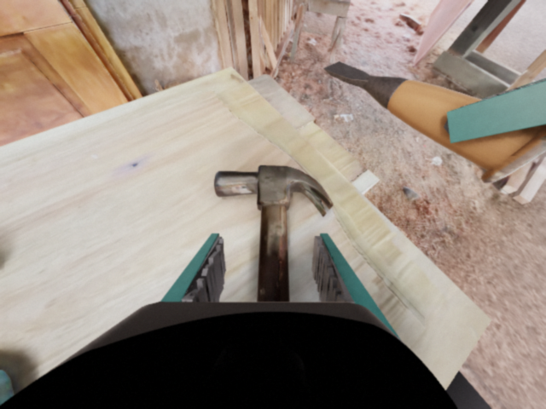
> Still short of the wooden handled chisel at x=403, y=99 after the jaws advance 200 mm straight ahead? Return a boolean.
False
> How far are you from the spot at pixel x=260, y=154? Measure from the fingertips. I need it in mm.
Roughly 165 mm.
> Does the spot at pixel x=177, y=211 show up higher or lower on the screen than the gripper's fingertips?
Higher.
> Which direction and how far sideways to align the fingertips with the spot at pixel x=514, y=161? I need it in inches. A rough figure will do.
7 in to the right.
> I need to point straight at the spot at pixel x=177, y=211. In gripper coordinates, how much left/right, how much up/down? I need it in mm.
104 mm to the left, 16 mm down.
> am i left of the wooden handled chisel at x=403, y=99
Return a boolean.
True
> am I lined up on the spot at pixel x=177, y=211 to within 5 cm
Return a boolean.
False
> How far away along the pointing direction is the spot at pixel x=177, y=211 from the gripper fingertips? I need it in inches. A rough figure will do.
Roughly 4 in.
